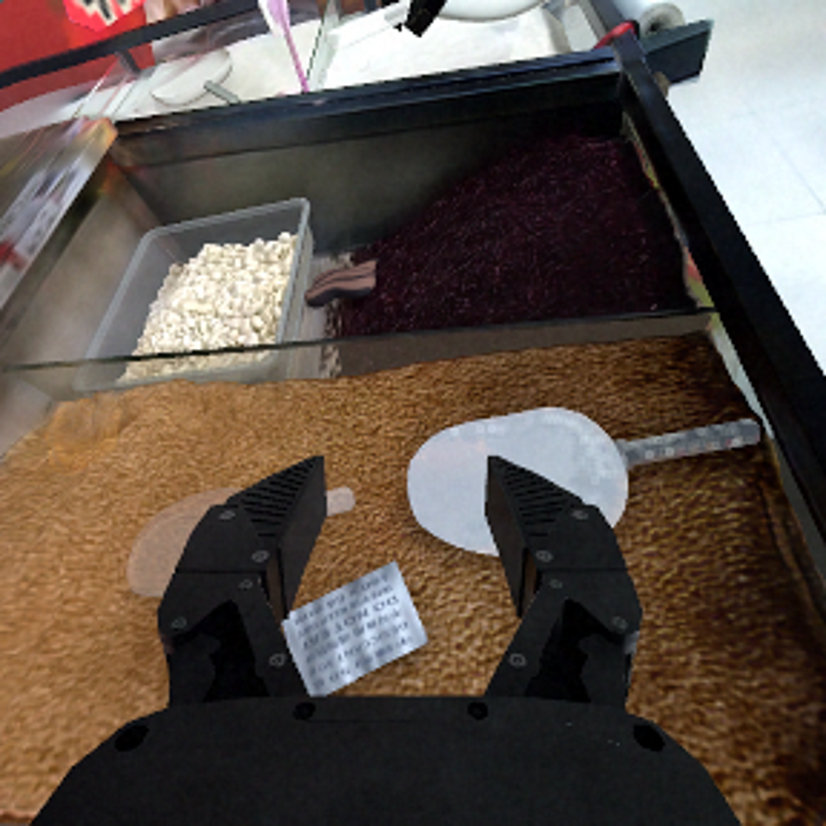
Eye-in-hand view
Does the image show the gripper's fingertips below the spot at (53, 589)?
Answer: no
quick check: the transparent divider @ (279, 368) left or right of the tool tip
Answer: left
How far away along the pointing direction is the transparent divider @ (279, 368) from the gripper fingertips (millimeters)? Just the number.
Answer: 310
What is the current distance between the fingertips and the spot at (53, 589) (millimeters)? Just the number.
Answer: 401
